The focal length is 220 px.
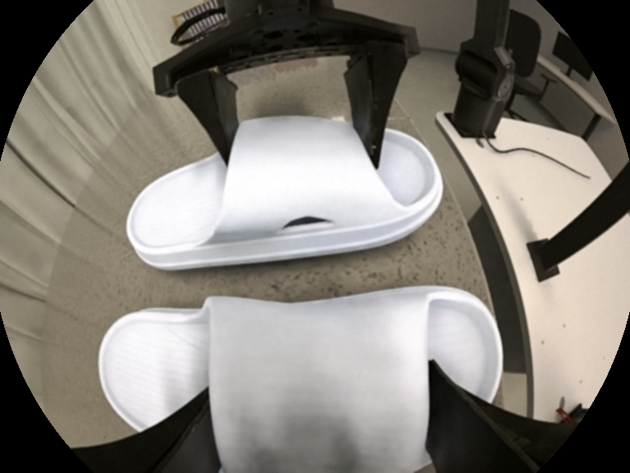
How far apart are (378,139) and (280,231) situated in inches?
2.86

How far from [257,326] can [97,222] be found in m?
0.342

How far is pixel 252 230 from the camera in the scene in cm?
10.2

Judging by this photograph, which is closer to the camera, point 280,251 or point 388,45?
point 388,45

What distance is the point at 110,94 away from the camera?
0.366m

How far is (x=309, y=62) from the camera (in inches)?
12.62

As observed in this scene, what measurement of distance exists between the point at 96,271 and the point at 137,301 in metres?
0.109

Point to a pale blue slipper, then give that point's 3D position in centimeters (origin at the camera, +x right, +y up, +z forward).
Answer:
[266,202], at (-2.1, 1.5, 9.3)

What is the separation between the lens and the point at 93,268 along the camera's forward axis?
0.178 meters

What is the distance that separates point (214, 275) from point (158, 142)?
0.905 ft

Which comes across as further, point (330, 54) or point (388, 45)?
point (330, 54)

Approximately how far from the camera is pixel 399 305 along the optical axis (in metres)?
0.075

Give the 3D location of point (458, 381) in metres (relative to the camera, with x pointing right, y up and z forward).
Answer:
(0.064, -0.064, 0.070)

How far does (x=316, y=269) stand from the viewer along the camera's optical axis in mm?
144

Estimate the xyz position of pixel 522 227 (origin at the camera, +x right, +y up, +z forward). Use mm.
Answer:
(305, 13, 228)

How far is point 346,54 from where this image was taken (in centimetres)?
9.7

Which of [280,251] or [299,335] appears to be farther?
[280,251]

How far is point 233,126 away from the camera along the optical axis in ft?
0.348
